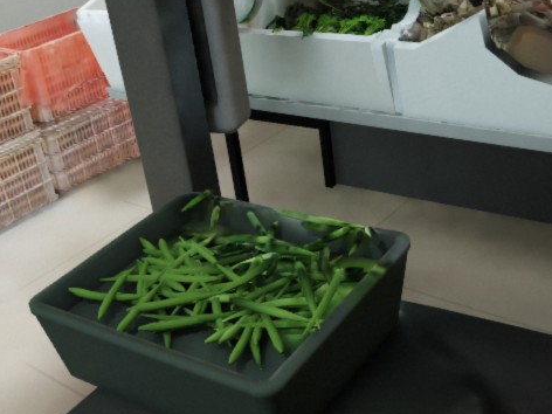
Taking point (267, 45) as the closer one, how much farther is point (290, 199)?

1.12m

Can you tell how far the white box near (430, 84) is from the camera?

1.54m

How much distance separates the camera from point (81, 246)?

2.75m

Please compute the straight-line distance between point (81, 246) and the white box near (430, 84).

1.59m

